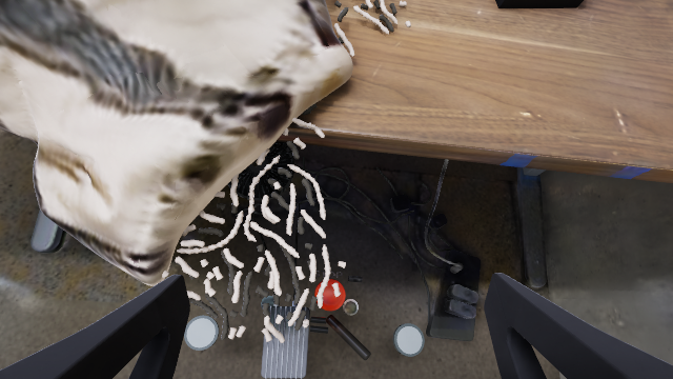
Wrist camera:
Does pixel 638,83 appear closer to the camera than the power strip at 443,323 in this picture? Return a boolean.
true
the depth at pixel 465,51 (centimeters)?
32.7
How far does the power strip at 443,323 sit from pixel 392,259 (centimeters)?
22.2
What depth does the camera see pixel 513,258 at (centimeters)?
120.7
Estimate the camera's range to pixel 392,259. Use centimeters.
115.4
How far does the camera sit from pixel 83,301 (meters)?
1.003
